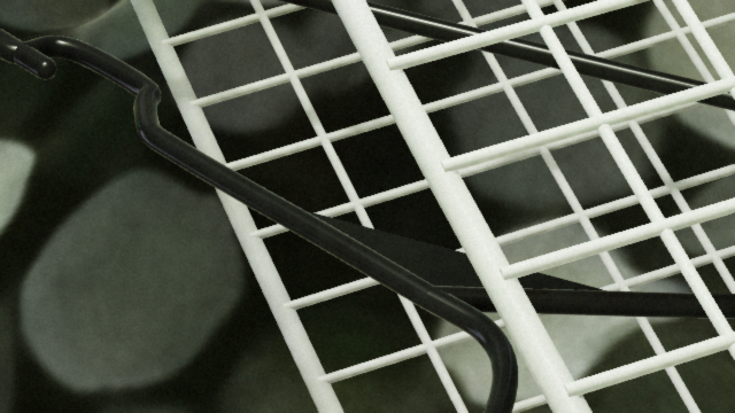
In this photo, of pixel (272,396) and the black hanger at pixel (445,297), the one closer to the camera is the black hanger at pixel (445,297).
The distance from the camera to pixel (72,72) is one hundred one centimetres.
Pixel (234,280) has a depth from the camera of ninety-four centimetres.
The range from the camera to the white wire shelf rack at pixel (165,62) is seventy-nine centimetres.
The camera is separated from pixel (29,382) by ninety-two centimetres.
